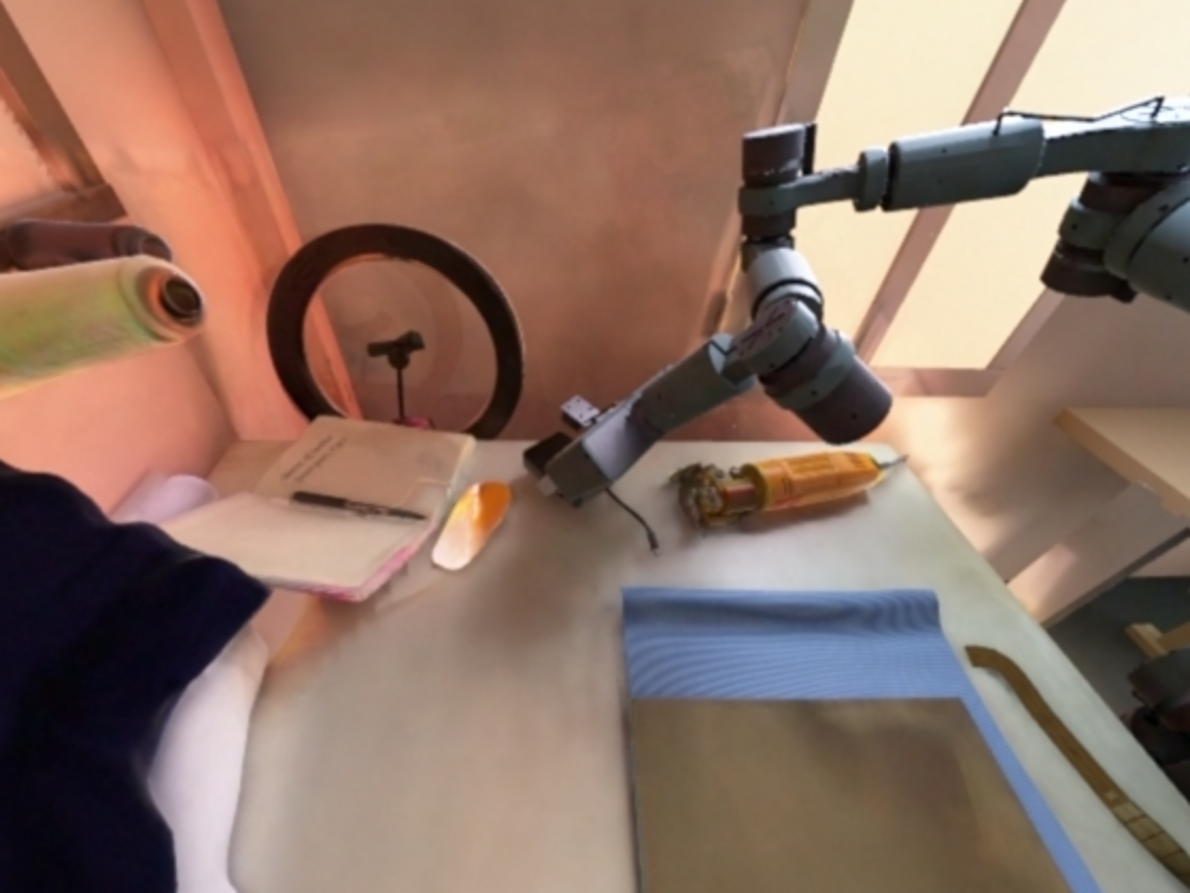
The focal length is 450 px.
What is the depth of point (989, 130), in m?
0.41
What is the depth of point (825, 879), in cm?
29.7
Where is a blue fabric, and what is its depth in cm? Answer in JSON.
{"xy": [780, 624], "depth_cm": 42.3}
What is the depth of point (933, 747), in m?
0.36
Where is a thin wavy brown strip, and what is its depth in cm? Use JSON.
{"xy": [1099, 783], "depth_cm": 34.8}
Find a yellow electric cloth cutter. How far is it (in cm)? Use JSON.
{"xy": [759, 487], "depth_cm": 50.0}
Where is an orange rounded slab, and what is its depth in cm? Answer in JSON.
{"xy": [453, 549], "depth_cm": 46.7}
